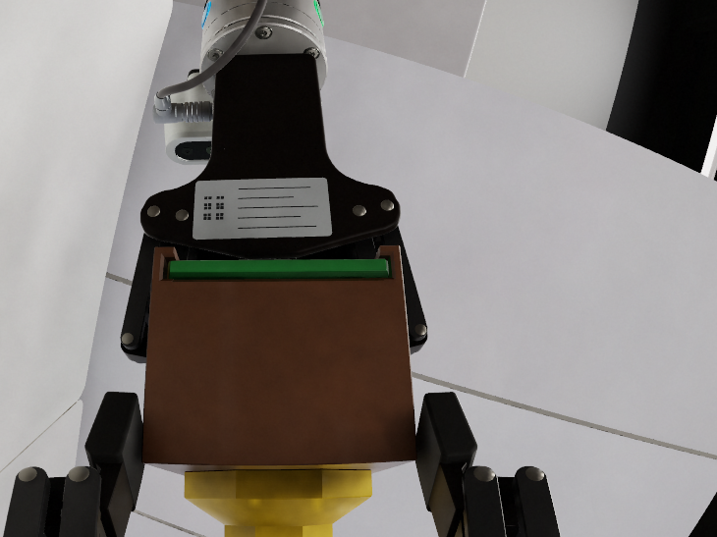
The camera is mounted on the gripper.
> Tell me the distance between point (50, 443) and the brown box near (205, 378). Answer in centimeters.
74 cm
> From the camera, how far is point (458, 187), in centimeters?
74 cm
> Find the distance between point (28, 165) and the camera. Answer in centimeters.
46 cm
